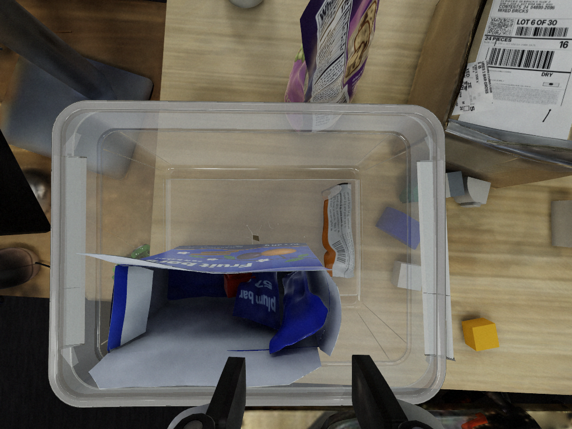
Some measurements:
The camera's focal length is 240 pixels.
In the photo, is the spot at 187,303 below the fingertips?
No
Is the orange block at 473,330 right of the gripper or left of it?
Right
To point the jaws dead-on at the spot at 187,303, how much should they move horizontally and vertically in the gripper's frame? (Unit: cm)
Left: 13.0 centimetres, then down: 3.0 centimetres
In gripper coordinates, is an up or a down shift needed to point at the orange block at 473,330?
Down
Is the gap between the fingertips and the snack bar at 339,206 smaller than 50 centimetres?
Yes
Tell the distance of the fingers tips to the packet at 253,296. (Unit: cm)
Around 14.4 centimetres
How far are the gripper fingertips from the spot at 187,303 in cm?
Around 23.4 centimetres
